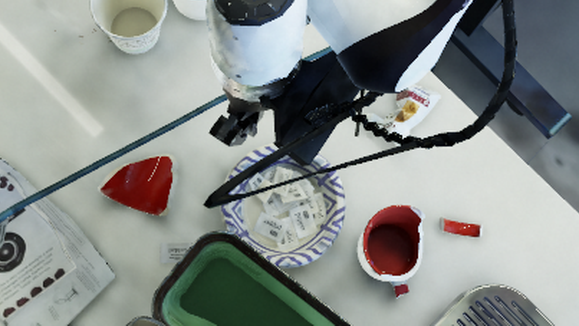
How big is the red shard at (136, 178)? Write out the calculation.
Physical size ≈ 7.7 cm
Edges: (112, 172), (175, 188)
Size in the image = √((175 - 112)² + (188 - 172)²) = 65 px
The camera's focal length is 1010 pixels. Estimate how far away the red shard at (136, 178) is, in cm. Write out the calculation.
Depth = focal length × physical size / size in the image = 1010 × 7.7 / 65 = 119.6 cm
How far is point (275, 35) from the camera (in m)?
0.845
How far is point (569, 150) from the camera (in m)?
2.241
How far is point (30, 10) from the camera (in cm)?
128.5
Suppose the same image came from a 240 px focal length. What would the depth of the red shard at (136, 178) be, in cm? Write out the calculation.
Depth = focal length × physical size / size in the image = 240 × 7.7 / 65 = 28.4 cm
